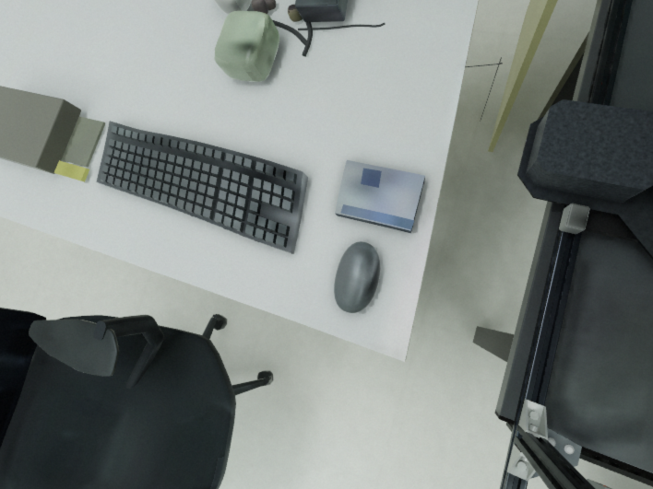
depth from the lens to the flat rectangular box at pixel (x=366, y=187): 52.2 centimeters
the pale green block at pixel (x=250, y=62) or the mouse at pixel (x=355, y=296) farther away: the pale green block
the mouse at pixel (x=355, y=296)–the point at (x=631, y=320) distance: 30.7 centimeters
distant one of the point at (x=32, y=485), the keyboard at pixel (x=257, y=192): the point at (x=32, y=485)
